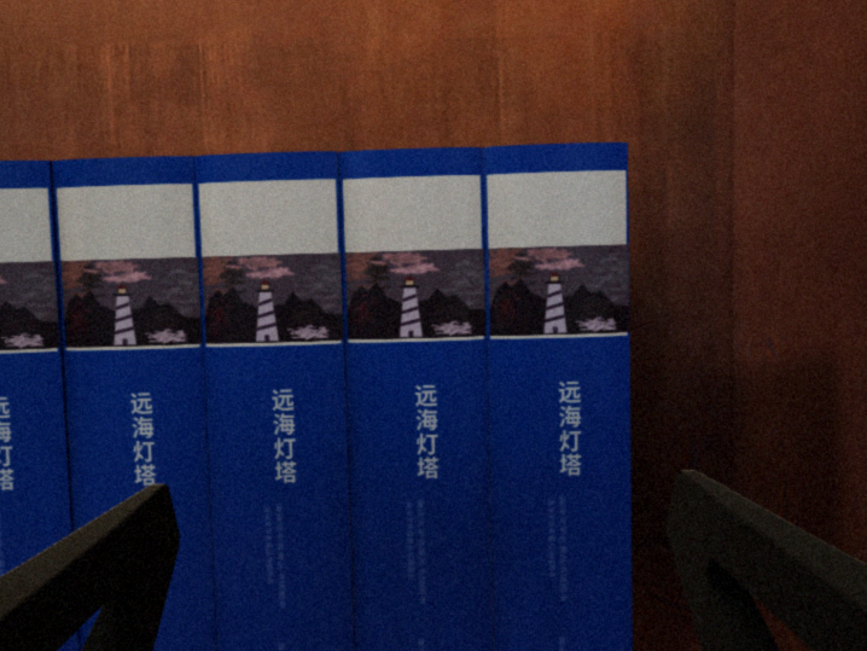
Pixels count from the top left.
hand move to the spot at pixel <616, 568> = 2.8 inches to the right, 3.9 inches down, 3.0 inches forward
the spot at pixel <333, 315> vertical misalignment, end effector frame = 0.6 inches down
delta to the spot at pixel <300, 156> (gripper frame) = 1.6 inches to the left, 1.4 inches up, 5.0 inches forward
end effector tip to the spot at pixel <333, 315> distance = 4.4 inches
